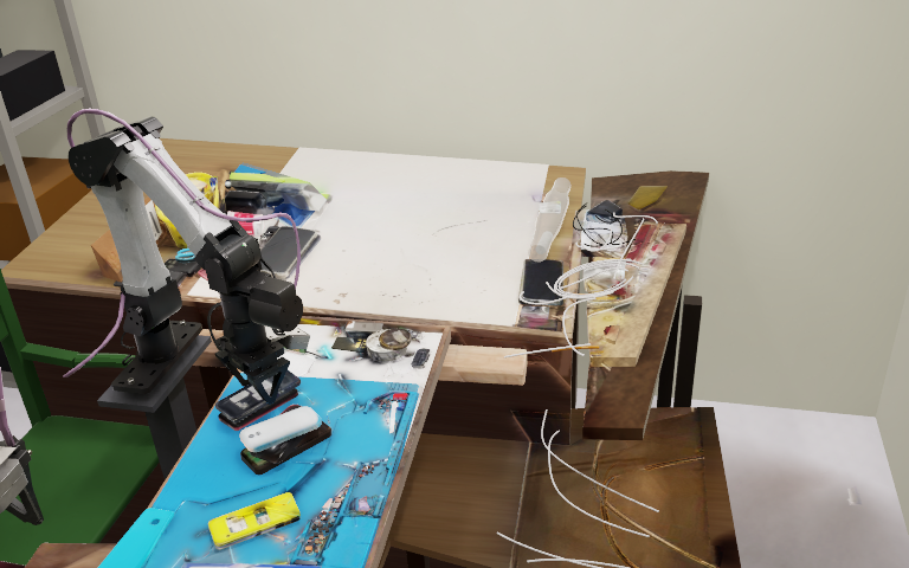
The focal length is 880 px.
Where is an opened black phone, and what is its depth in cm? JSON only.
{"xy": [239, 411], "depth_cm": 139.8}
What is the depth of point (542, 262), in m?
1.813
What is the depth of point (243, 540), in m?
1.205
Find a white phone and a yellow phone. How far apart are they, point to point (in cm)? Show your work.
White phone: pixel (253, 439), depth ≈ 132.5 cm
Yellow phone: pixel (277, 505), depth ≈ 124.7 cm
Offset across the image ≈ 9.5 cm
Depth offset = 132.5 - 124.7 = 7.8 cm
Total distance = √(offset across the image² + depth offset²) = √(9.5² + 7.8²) = 12.3 cm
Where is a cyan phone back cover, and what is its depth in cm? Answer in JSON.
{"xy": [134, 541], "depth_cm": 120.8}
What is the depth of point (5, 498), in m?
0.706
